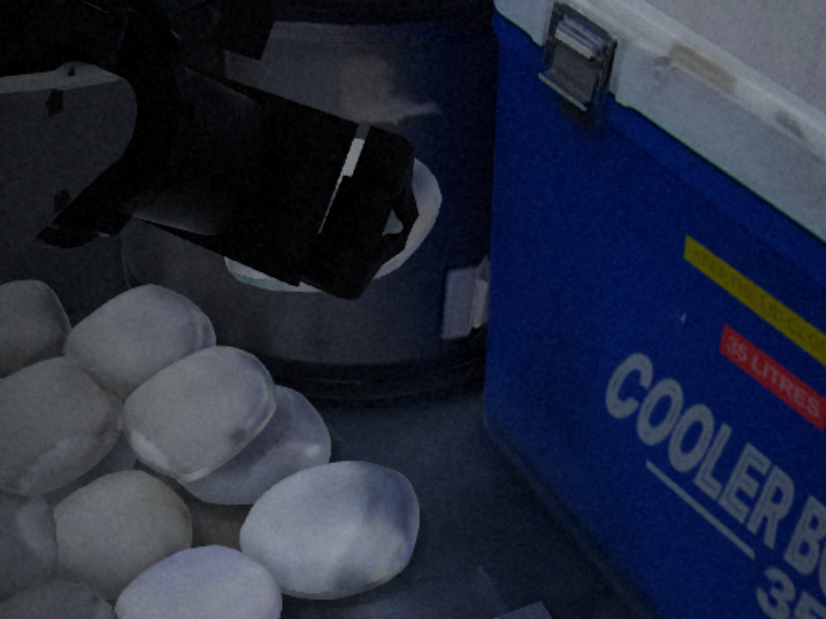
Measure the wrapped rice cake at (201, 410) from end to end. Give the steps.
Real span ≈ 9.9 cm
Opposite edges: (135, 455), (266, 368)
Span in pixels = sqrt((266 - 135)^2 + (455 - 368)^2) = 157 px
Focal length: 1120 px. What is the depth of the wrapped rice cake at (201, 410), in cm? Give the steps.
Distance from the camera = focal length * real span / span in pixels = 1120 * 9.9 / 157 = 70.6 cm
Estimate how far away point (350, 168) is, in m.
0.514
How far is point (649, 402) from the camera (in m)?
0.584
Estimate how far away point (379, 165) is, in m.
0.441
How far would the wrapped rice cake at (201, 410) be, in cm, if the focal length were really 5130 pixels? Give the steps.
Distance from the camera = focal length * real span / span in pixels = 5130 * 9.9 / 157 = 323.5 cm
